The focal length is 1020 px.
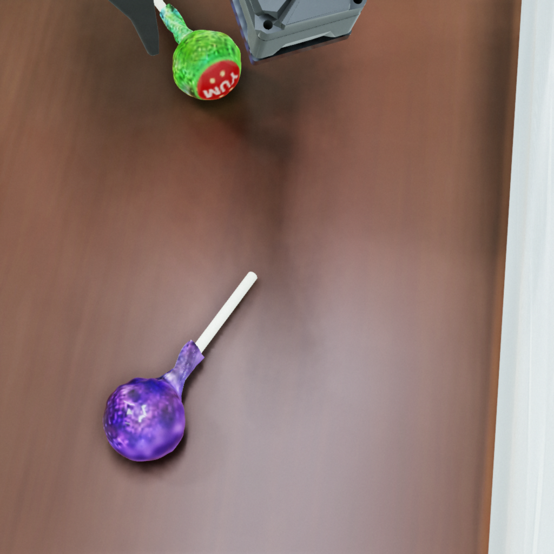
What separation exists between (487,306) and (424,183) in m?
0.052

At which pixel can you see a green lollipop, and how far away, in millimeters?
(204,66), 366 millimeters

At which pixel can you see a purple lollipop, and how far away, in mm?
(135, 415), 309 mm

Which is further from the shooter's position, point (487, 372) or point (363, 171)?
point (363, 171)

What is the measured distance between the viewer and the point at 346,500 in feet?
1.065

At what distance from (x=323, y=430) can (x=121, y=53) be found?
0.554ft

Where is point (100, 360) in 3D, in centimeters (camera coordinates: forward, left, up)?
(34.4, 5.9, -2.8)

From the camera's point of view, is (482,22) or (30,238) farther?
(482,22)

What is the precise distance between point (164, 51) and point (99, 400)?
0.142 metres

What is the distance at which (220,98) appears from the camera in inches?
15.29

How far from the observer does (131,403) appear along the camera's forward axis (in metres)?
0.311

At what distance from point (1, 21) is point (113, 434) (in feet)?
0.604

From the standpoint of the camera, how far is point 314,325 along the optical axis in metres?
0.350

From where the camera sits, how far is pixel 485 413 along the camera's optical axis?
337 mm

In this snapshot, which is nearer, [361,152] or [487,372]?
[487,372]

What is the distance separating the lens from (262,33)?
0.727 feet

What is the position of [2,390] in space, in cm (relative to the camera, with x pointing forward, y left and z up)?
(33.9, 9.1, -3.8)

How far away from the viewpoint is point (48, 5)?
1.333 ft

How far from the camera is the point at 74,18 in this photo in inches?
15.89
